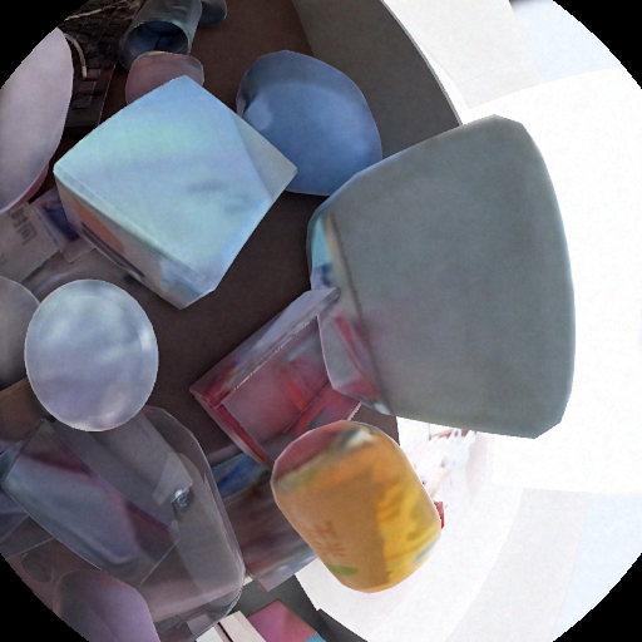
Given the red container near (289, 384) and the yellow snack container near (346, 460), the farther one from the lens is the red container.
The scene depth at the large pale rounded block near (478, 247) is 4.7 in.
Of the spot at (89, 347) and the pale box near (191, 154), the camera is closer to the spot at (89, 347).
For the spot at (475, 182) versus the spot at (334, 154), closer to the camera is the spot at (475, 182).
